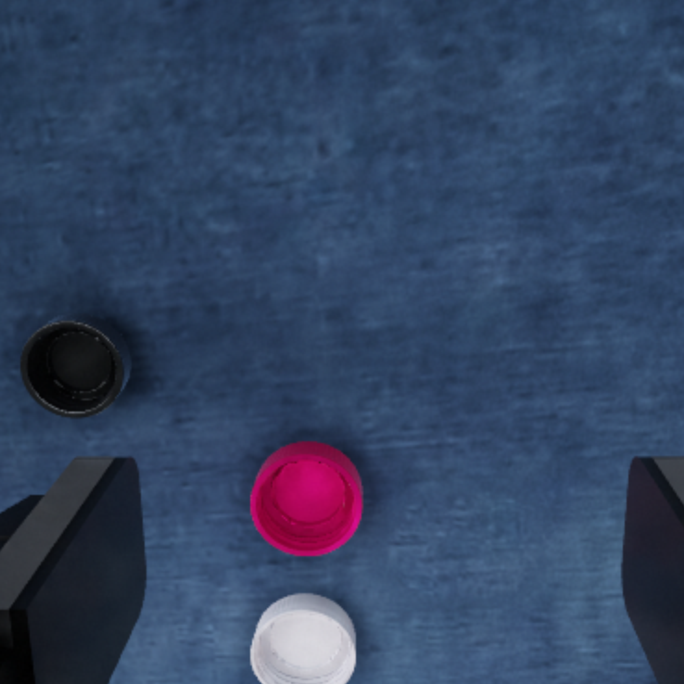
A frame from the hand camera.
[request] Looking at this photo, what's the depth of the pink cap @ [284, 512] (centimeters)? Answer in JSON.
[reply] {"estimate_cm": 29.5}
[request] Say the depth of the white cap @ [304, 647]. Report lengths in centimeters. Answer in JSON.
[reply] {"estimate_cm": 30.8}
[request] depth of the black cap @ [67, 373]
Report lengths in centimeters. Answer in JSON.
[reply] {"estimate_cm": 28.4}
